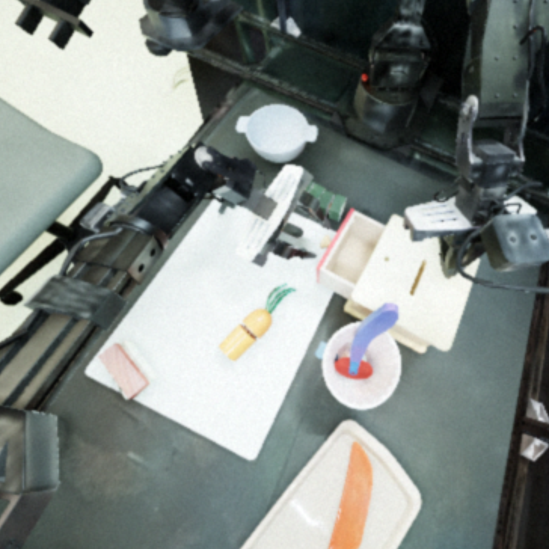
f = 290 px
Depth reading at the toy knife near column 353, row 531? Use millimeters.

~421 mm.

Camera-to-point column 300, row 228 range? Use millimeters.

~544 mm.

In this photo, does point column 192, row 468 lie less than 1000 mm from the point the shot was taken from? (Y/N)

Y.

Is the blue utensil near column 356, row 367 farther from the camera than point column 98, row 410, or is it the other way around?

Point column 98, row 410.

Depth ordering question: the rectangular block near column 118, row 356 in front of the blue grey bowl near column 281, row 131 relative to the camera? (Y/N)

Y.

